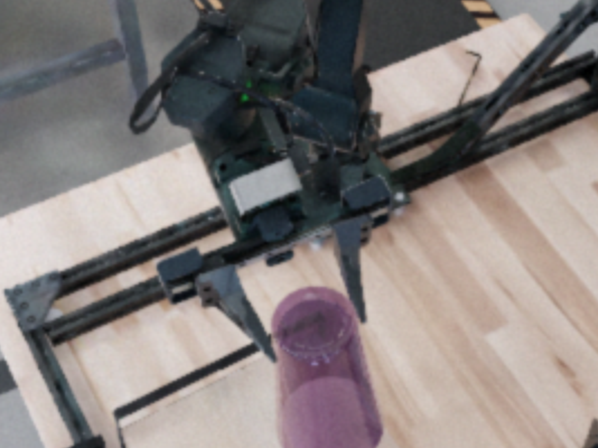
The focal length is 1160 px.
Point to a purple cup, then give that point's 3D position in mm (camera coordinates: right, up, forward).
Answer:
[319,415], at (15, -143, 861)

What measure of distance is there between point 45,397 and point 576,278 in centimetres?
57.3

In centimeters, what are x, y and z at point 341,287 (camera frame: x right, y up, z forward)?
(4.6, -6.9, 124.3)

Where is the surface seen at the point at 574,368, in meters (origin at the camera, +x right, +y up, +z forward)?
(0.281, -0.148, 1.181)

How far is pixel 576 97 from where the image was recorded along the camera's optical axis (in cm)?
138.5

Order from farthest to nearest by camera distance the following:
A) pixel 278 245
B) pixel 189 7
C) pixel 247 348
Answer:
1. pixel 189 7
2. pixel 247 348
3. pixel 278 245

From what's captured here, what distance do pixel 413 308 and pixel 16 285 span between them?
42.0 centimetres

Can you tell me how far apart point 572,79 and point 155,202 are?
1.734 ft

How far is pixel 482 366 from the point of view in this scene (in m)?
1.183

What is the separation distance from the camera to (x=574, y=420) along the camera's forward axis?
1.144 metres

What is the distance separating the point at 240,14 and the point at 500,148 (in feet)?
1.760

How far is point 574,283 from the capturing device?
124.6cm

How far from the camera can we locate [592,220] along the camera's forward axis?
1.298m

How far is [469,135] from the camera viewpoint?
1298 millimetres

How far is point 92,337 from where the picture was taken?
1.206 meters

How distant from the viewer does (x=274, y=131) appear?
53.06 inches

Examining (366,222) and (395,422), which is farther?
(395,422)

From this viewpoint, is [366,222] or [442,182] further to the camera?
[442,182]
